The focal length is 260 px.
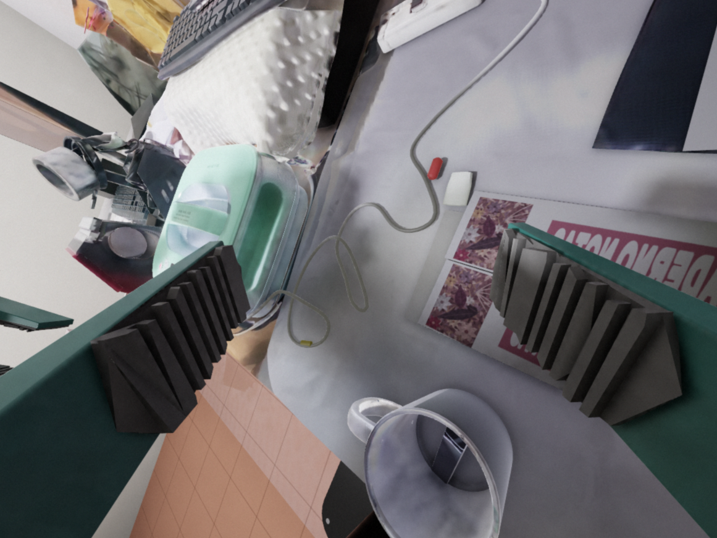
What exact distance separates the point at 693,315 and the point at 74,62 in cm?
198.5

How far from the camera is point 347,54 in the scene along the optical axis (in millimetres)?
420

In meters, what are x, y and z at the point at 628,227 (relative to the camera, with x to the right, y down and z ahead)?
(0.209, -0.031, 0.216)

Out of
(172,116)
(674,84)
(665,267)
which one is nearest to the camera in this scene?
(665,267)

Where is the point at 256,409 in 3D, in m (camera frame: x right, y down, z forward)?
(-0.578, 0.792, 1.413)

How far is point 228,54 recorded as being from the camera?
1.166 feet

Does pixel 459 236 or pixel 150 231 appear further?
pixel 150 231

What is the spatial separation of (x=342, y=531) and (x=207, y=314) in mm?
875

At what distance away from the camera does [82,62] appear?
1175 millimetres

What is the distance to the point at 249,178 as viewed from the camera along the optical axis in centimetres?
34.1

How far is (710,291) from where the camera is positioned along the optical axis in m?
0.186

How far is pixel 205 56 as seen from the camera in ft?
1.389

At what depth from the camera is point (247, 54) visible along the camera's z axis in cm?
32.7

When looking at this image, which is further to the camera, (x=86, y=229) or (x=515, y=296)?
(x=86, y=229)

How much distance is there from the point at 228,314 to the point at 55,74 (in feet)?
6.201

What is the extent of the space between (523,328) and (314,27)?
427 mm

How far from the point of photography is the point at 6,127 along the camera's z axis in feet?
2.289
